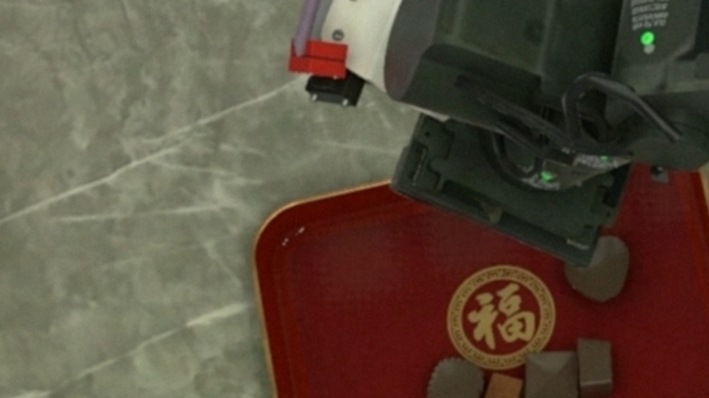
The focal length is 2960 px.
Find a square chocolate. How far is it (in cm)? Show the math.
Position in the image: (556, 379)
Edge pixels: (525, 379), (577, 379)
Apparent size = 577 - 525 = 52 px
Real size ≈ 2.7 cm
Distance from the camera = focal length · real size / apparent size = 2960 · 2.7 / 52 = 153.7 cm
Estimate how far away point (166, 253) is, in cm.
156.4
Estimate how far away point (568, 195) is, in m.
1.337
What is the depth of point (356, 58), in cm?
130.0
